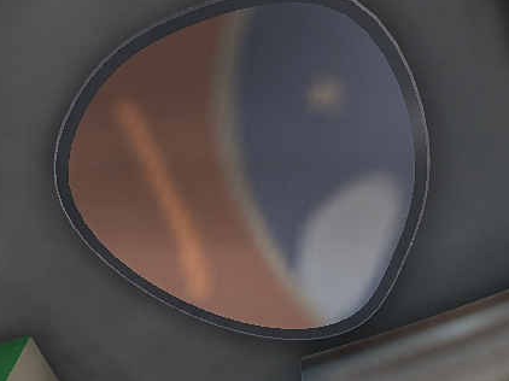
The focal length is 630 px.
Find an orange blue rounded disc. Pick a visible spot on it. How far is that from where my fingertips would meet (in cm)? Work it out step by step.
Where the fingertips would meet: pixel (241, 272), depth ~ 7.5 cm
Orange blue rounded disc: pixel (186, 165), depth ~ 11.4 cm
Ahead = object depth - fingertip depth = 11.4 - 7.5 = 3.9 cm
Right of the fingertips ~ -0.9 cm
Down from the fingertips ~ -1.3 cm
Distance = sqrt(ahead**2 + right**2 + down**2) = sqrt(3.9**2 + (-0.9)**2 + (-1.3)**2) = 4.2 cm
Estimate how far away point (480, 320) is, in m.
0.119
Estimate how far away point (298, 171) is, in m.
0.112
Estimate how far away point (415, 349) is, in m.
0.119
